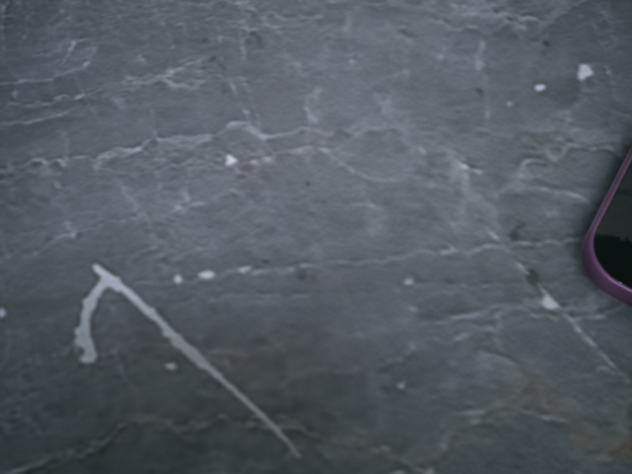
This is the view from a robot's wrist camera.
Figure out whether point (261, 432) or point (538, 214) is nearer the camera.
point (261, 432)
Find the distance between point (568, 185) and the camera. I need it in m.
roughly 0.215 m
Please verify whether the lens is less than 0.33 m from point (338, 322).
yes
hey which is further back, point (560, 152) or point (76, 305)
point (560, 152)
